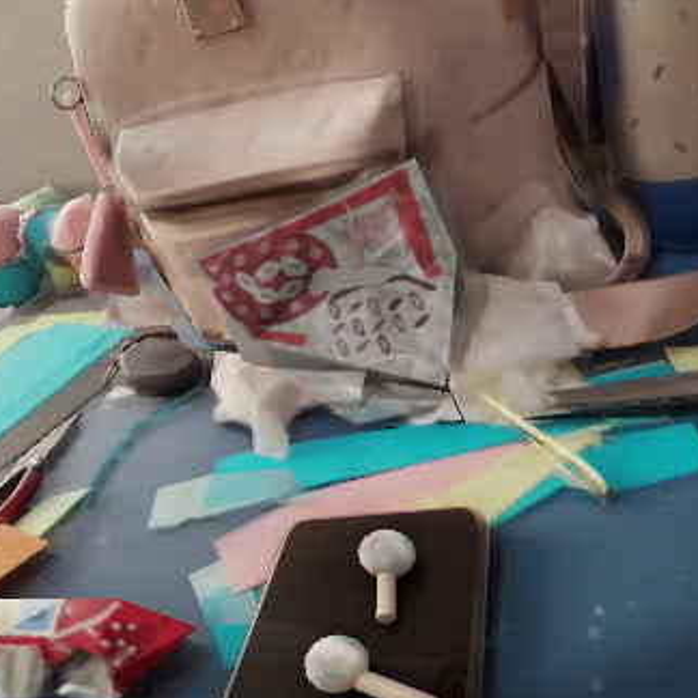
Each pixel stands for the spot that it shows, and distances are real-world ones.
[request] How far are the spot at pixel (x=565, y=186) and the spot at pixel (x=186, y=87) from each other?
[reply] About 19.8 centimeters, straight-line.
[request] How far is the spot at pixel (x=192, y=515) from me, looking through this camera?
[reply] The spot at pixel (x=192, y=515) sits about 32.6 centimeters away.
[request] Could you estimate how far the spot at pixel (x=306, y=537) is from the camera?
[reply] Maybe 27.6 centimeters.
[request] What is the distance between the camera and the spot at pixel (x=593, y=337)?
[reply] Its depth is about 33.3 centimeters.
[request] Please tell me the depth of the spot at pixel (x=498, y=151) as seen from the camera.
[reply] It's about 36.7 centimeters away.
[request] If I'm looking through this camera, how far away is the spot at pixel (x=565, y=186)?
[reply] I'd say 39.8 centimeters.
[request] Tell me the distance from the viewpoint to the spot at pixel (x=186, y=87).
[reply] I'd estimate 36.2 centimeters.
